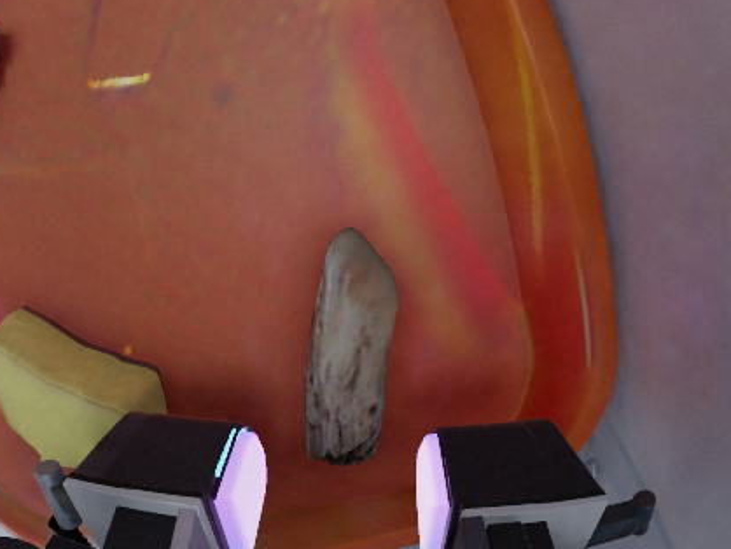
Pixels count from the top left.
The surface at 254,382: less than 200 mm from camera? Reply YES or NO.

YES

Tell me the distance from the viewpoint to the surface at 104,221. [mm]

Roughly 100 mm

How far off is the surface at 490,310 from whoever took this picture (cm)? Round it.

Roughly 11 cm

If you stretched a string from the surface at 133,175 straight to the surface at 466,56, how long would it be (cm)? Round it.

Roughly 9 cm

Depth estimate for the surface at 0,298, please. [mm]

Roughly 107 mm

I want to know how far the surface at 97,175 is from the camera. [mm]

Roughly 96 mm

